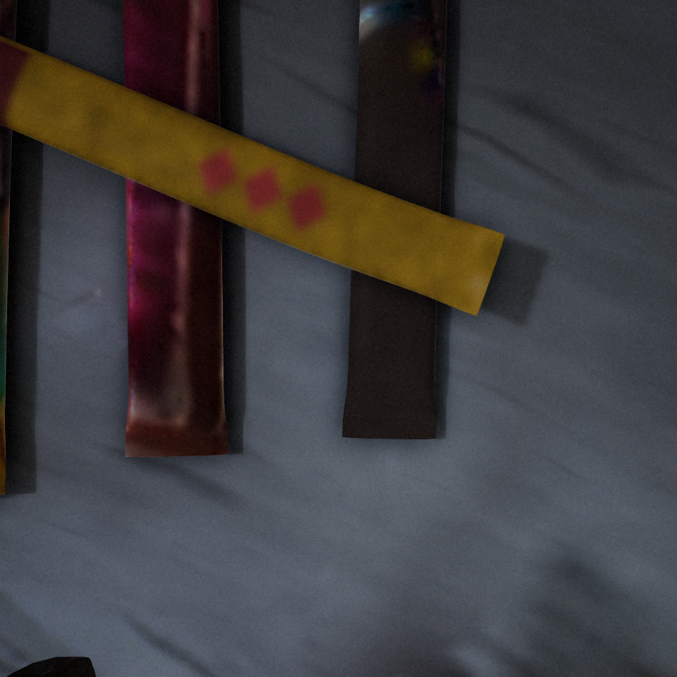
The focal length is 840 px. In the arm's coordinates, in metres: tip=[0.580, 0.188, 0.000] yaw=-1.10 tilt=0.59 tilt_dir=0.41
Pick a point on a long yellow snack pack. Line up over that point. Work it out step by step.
Long yellow snack pack: at (118, 118)
Going straight down, the gripper lands at: (464, 440)
Error right in the image ≈ -0.075 m
Error up in the image ≈ 0.072 m
Image right, in the arm's axes = (cos(yaw), sin(yaw)) = (cos(-1.10), sin(-1.10)) = (0.454, -0.891)
Image up, in the arm's axes = (-sin(yaw), cos(yaw)) = (0.891, 0.454)
Move = error right × image right + error up × image up = -0.075 × (0.454, -0.891) + 0.072 × (0.891, 0.454) = (0.030, 0.100) m
Goal = tip + move = (0.580, 0.188) + (0.030, 0.100) = (0.610, 0.288) m
Distance to move = √(0.030² + 0.100²) = 0.104 m
Already lined up (within 0.02 m)? 0.104 ≥ 0.02, so no
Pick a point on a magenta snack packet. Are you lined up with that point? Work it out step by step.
Magenta snack packet: at (173, 233)
Going straight down, the gripper lands at: (464, 440)
Error right in the image ≈ -0.067 m
Error up in the image ≈ 0.049 m
Image right, in the arm's axes = (cos(yaw), sin(yaw)) = (cos(-1.10), sin(-1.10)) = (0.454, -0.891)
Image up, in the arm's axes = (-sin(yaw), cos(yaw)) = (0.891, 0.454)
Move = error right × image right + error up × image up = -0.067 × (0.454, -0.891) + 0.049 × (0.891, 0.454) = (0.013, 0.082) m
Goal = tip + move = (0.580, 0.188) + (0.013, 0.082) = (0.593, 0.270) m
Distance to move = √(0.013² + 0.082²) = 0.083 m
Lined up (within 0.02 m)? 0.083 ≥ 0.02, so no
